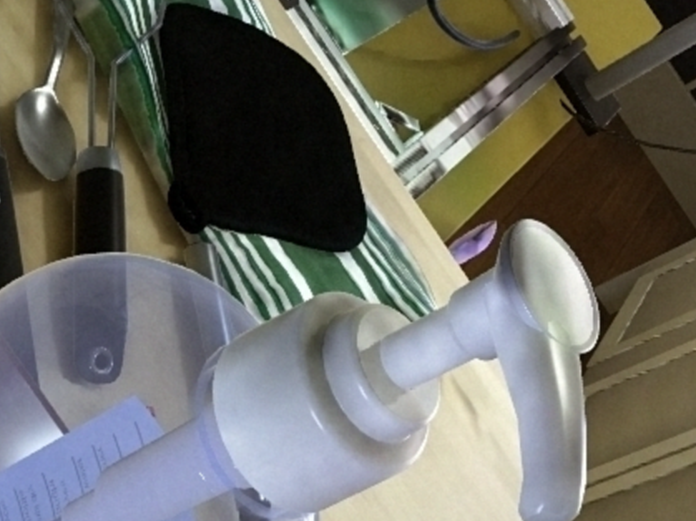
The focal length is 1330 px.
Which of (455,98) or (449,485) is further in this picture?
(455,98)

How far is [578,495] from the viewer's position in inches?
6.73

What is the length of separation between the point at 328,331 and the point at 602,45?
56.22 inches

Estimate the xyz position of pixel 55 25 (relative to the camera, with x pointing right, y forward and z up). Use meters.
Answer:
(-0.170, 0.764, 0.136)

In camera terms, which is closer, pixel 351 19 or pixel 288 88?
pixel 288 88

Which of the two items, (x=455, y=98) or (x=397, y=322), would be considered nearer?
(x=397, y=322)

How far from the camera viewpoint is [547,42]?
1.39 metres

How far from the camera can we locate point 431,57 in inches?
49.97

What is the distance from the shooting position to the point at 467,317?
7.41 inches

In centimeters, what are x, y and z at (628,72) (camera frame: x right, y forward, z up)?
(30.4, 143.3, 20.4)

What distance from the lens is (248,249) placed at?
0.79m

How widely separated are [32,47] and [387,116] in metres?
0.40

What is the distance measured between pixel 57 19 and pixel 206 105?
0.10 meters

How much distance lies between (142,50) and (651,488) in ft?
4.51

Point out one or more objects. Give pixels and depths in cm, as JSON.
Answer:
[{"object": "kitchen utensil", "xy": [100, 213], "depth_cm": 70.5}, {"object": "black pot holder", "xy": [278, 118], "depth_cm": 85.1}, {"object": "metal spoon", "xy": [37, 125], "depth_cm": 73.3}]

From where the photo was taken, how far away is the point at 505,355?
0.18m

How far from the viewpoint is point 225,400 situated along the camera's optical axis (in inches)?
8.10

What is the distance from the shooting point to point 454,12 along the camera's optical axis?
1.34 metres
